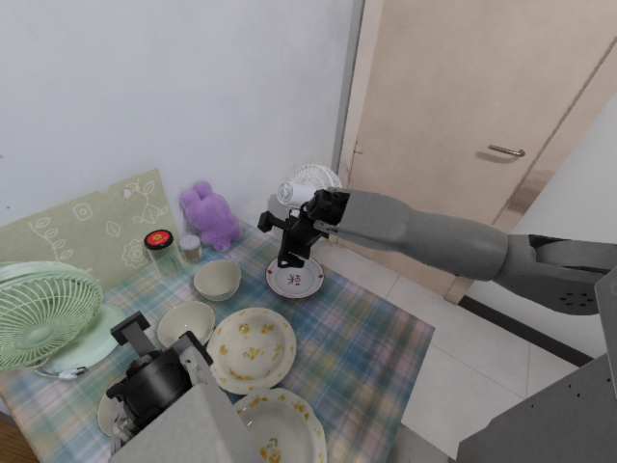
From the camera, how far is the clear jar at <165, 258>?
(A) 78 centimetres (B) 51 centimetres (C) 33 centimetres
A
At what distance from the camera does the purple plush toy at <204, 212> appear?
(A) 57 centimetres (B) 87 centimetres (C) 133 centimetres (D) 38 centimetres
B
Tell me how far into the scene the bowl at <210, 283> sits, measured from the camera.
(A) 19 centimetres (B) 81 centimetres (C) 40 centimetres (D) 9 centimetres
B
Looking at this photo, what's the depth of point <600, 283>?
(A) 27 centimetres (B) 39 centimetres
A
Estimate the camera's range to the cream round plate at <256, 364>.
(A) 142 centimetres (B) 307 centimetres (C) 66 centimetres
C
